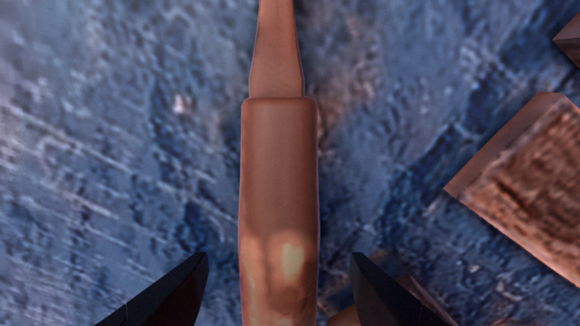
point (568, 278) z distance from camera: 13.2 cm
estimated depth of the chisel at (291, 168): 9.1 cm
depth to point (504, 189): 11.4 cm
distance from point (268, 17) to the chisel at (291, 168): 4.9 cm
